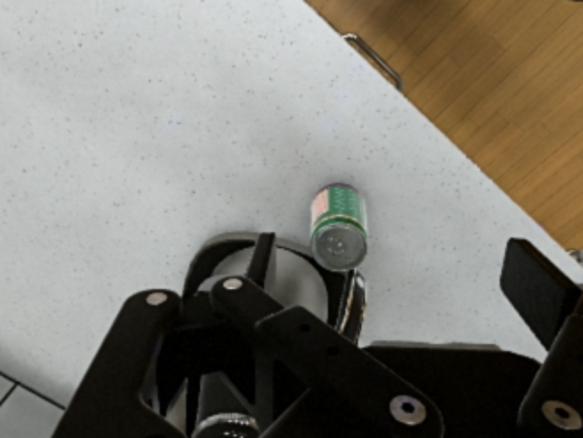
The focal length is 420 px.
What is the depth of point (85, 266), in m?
0.514
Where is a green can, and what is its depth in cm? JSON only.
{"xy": [332, 211], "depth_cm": 39.1}
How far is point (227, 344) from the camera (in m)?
0.110
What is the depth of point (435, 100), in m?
1.304
